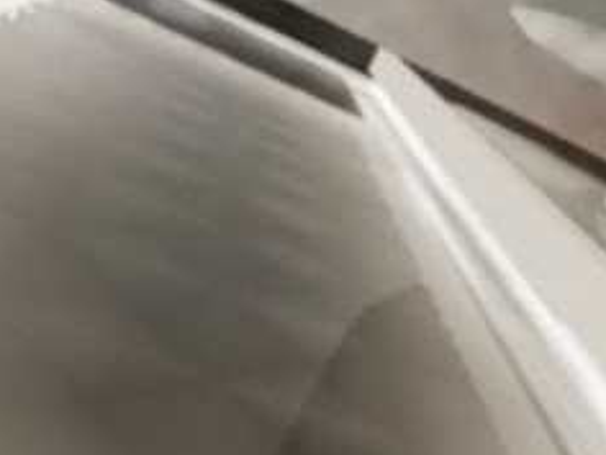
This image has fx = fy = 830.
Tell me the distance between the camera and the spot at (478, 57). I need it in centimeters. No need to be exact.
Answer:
52
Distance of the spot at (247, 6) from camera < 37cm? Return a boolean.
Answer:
False
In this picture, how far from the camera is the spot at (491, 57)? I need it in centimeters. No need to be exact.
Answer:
52
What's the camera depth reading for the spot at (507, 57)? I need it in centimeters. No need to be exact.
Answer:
53
